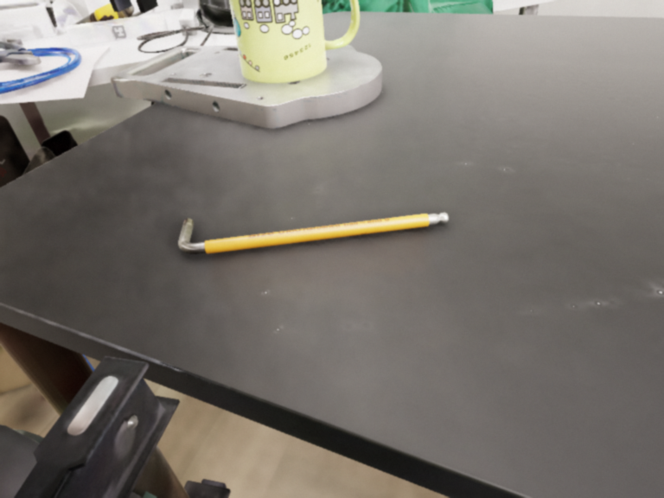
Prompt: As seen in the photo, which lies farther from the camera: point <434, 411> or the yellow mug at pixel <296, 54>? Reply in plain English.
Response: The farther one is the yellow mug at pixel <296, 54>.

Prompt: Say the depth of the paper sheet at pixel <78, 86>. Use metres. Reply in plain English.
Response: It's roughly 0.617 m from the lens.

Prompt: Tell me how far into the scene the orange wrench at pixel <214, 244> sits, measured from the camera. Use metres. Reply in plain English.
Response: 0.252 m, roughly.

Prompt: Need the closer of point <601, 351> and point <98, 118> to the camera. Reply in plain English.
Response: Point <601, 351>, I think.

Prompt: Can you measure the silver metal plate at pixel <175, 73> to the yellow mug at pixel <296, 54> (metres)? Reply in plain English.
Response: Roughly 0.145 m.

